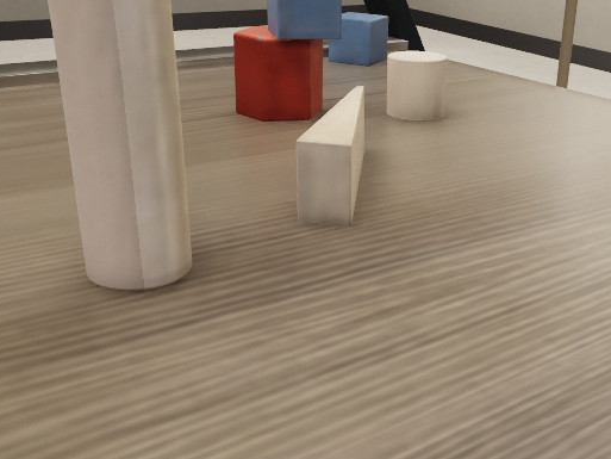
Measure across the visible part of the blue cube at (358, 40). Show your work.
Physical size ≈ 3.5 cm
Endpoints: (356, 65), (361, 13)
Size in pixels = sqrt((361 - 356)^2 + (65 - 13)^2) = 52 px
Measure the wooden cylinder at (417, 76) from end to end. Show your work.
Physical size ≈ 3.6 cm
Endpoints: (417, 51), (417, 120)
Size in pixels = 120 - 51 = 69 px
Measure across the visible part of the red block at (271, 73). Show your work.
Physical size ≈ 4.3 cm
Endpoints: (234, 73), (322, 73)
Size in pixels = 322 - 234 = 88 px
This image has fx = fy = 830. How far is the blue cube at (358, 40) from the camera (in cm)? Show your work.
Distance from the camera = focal length * physical size / size in pixels = 830 * 3.5 / 52 = 55.9 cm
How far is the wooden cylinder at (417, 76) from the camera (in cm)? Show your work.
Distance from the camera = focal length * physical size / size in pixels = 830 * 3.6 / 69 = 43.3 cm
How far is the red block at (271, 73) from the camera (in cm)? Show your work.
Distance from the camera = focal length * physical size / size in pixels = 830 * 4.3 / 88 = 40.6 cm
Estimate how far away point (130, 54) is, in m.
0.207
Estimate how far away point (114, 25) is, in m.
0.203
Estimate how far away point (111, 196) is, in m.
0.221
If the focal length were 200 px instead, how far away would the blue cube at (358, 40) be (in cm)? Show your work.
Distance from the camera = focal length * physical size / size in pixels = 200 * 3.5 / 52 = 13.5 cm
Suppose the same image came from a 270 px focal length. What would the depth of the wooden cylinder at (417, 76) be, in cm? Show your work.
Distance from the camera = focal length * physical size / size in pixels = 270 * 3.6 / 69 = 14.1 cm
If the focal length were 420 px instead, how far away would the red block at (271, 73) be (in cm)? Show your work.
Distance from the camera = focal length * physical size / size in pixels = 420 * 4.3 / 88 = 20.5 cm
